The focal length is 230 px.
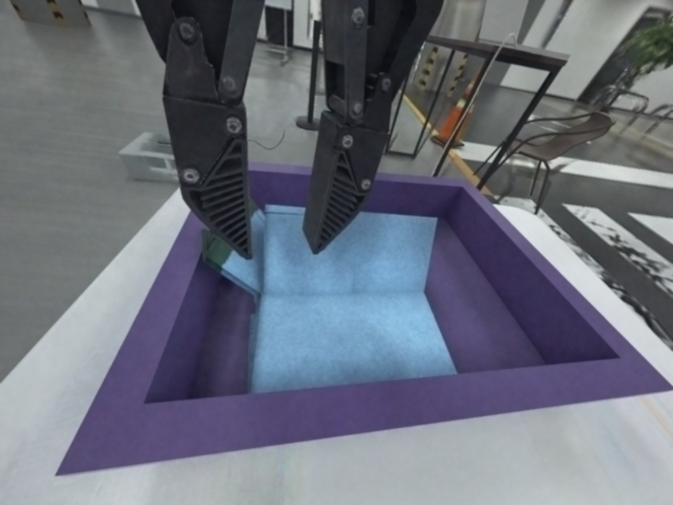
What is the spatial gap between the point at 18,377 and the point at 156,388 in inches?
4.98

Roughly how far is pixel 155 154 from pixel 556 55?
6.678ft

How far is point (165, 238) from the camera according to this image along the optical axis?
0.258 m

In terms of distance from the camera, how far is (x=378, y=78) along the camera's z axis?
87 millimetres

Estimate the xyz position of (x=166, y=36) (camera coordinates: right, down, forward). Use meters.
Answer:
(-0.048, -0.061, 0.065)

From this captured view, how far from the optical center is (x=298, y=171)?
0.934 feet

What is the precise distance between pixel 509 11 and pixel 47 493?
148.9cm

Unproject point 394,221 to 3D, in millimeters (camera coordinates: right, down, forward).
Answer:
(52, -27, 208)

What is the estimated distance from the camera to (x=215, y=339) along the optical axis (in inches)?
7.36

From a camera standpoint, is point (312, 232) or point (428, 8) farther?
point (312, 232)

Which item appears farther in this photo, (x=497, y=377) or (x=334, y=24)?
(x=497, y=377)

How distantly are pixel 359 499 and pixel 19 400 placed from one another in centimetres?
22.3

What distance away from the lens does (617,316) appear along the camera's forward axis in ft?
0.909

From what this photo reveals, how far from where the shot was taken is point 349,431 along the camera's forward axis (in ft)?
0.374

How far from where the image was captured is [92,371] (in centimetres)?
16.4

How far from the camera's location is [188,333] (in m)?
0.157

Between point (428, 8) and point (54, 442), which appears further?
point (54, 442)
